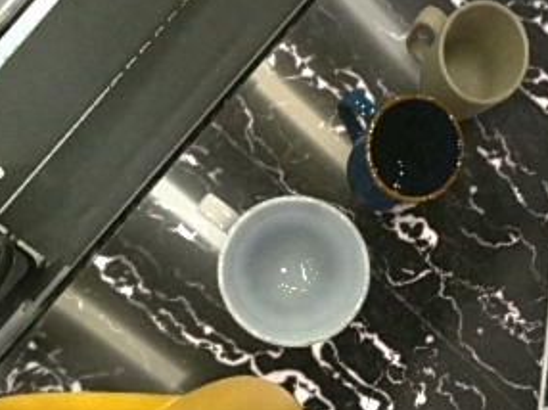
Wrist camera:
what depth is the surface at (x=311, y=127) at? Approximately 31.5 cm.
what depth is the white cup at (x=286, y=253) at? Approximately 27.5 cm.
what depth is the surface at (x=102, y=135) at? Approximately 31.1 cm.
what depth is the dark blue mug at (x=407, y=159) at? Approximately 29.7 cm.
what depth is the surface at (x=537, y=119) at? Approximately 31.5 cm.
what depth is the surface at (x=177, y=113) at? Approximately 31.4 cm.
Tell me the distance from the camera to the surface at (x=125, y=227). Approximately 30.4 cm.
